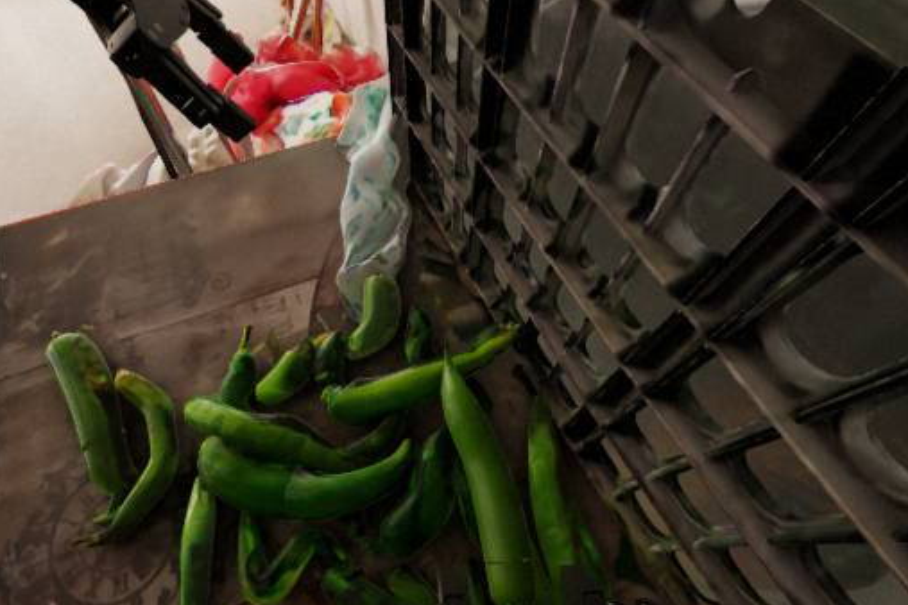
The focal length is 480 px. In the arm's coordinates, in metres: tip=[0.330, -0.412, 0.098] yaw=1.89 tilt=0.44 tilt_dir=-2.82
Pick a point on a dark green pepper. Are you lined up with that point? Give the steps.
Dark green pepper: at (425, 494)
Where the gripper would land: (479, 596)
Error right in the picture ≈ -0.026 m
Error up in the picture ≈ 0.050 m
Picture right, in the arm's axes = (cos(yaw), sin(yaw)) = (cos(1.89), sin(1.89)) = (-0.314, 0.949)
Picture up, in the arm's axes = (-sin(yaw), cos(yaw)) = (-0.949, -0.314)
Move = error right × picture right + error up × picture up = -0.026 × (-0.314, 0.949) + 0.050 × (-0.949, -0.314) = (-0.039, -0.040) m
New position = tip + move = (0.330, -0.412) + (-0.039, -0.040) = (0.291, -0.452) m
Length of the move = √((-0.039)² + (-0.040)²) = 0.056 m
Lined up (within 0.02 m)? 0.056 ≥ 0.02, so no
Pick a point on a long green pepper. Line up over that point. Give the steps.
Long green pepper: at (493, 489)
Where the gripper would land: (479, 596)
Error right in the picture ≈ 0.010 m
Error up in the picture ≈ 0.048 m
Picture right, in the arm's axes = (cos(yaw), sin(yaw)) = (cos(1.89), sin(1.89)) = (-0.314, 0.949)
Picture up, in the arm's axes = (-sin(yaw), cos(yaw)) = (-0.949, -0.314)
Move = error right × picture right + error up × picture up = 0.010 × (-0.314, 0.949) + 0.048 × (-0.949, -0.314) = (-0.049, -0.006) m
New position = tip + move = (0.330, -0.412) + (-0.049, -0.006) = (0.281, -0.418) m
Length of the move = √((-0.049)² + (-0.006)²) = 0.049 m
Lined up before moving (within 0.02 m)? 0.049 ≥ 0.02, so no
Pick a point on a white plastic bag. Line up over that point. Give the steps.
White plastic bag: at (373, 237)
Where the gripper would land: (479, 596)
Error right in the picture ≈ -0.054 m
Error up in the picture ≈ 0.241 m
Picture right, in the arm's axes = (cos(yaw), sin(yaw)) = (cos(1.89), sin(1.89)) = (-0.314, 0.949)
Picture up, in the arm's axes = (-sin(yaw), cos(yaw)) = (-0.949, -0.314)
Move = error right × picture right + error up × picture up = -0.054 × (-0.314, 0.949) + 0.241 × (-0.949, -0.314) = (-0.212, -0.127) m
New position = tip + move = (0.330, -0.412) + (-0.212, -0.127) = (0.118, -0.539) m
Length of the move = √((-0.212)² + (-0.127)²) = 0.247 m
Lined up before moving (within 0.02 m)? 0.247 ≥ 0.02, so no
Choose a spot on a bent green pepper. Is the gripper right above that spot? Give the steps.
Bent green pepper: at (124, 521)
Where the gripper would land: (479, 596)
Error right in the picture ≈ -0.197 m
Error up in the picture ≈ 0.043 m
Picture right, in the arm's axes = (cos(yaw), sin(yaw)) = (cos(1.89), sin(1.89)) = (-0.314, 0.949)
Picture up, in the arm's axes = (-sin(yaw), cos(yaw)) = (-0.949, -0.314)
Move = error right × picture right + error up × picture up = -0.197 × (-0.314, 0.949) + 0.043 × (-0.949, -0.314) = (0.021, -0.200) m
New position = tip + move = (0.330, -0.412) + (0.021, -0.200) = (0.351, -0.612) m
Length of the move = √(0.021² + (-0.200)²) = 0.201 m
Lined up (within 0.02 m)? 0.201 ≥ 0.02, so no
